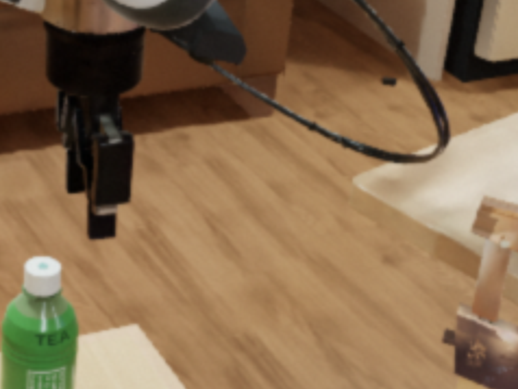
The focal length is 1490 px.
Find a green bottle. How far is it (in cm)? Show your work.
Location: (33, 329)
Opposite edges: (0, 356), (75, 358)
Span in the image = sqrt((75 - 0)^2 + (358 - 356)^2) = 75 px
Physical span: about 6.3 cm
Depth = focal length * physical span / span in the image = 1490 * 6.3 / 75 = 125.2 cm
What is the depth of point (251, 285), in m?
2.393
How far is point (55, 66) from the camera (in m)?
1.093
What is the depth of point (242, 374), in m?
2.183
